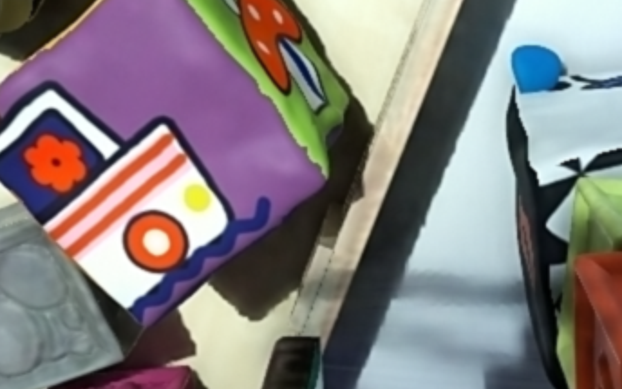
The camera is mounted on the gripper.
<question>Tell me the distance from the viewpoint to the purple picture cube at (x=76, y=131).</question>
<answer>Close to 27.7 cm.</answer>
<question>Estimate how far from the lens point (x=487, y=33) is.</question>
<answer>Roughly 34.2 cm from the viewpoint.</answer>
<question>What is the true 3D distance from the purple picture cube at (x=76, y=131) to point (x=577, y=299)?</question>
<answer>About 14.2 cm apart.</answer>
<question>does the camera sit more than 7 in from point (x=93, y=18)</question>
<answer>yes</answer>
